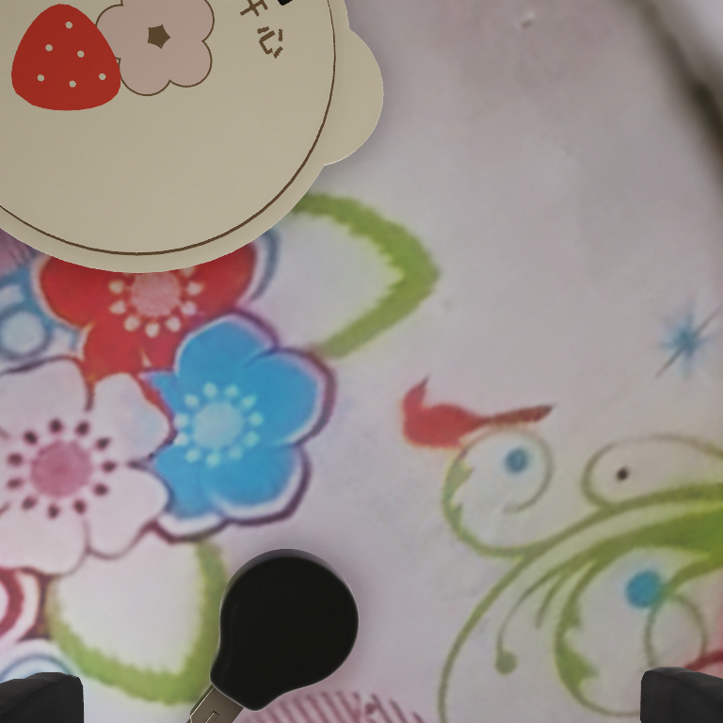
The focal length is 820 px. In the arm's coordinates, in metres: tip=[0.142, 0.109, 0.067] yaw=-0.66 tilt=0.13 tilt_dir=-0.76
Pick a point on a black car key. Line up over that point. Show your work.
Black car key: pixel (288, 637)
Where the gripper would land: (314, 591)
Gap right in the image ~ -0.005 m
Gap up in the image ~ -0.009 m
Image right, in the arm's axes = (cos(yaw), sin(yaw)) = (cos(-0.66), sin(-0.66)) = (0.790, -0.613)
Image up, in the arm's axes = (-sin(yaw), cos(yaw)) = (0.613, 0.790)
Move = gap right * image right + gap up * image up = -0.005 * (0.790, -0.613) + (-0.009) * (0.613, 0.790) = (-0.009, -0.004) m
New position = tip + move = (0.142, 0.109) + (-0.009, -0.004) = (0.133, 0.105) m
Distance to move = sqrt((-0.009)**2 + (-0.004)**2) = 0.010 m
Lined up already (within 0.02 m)? 0.010 < 0.02, so yes
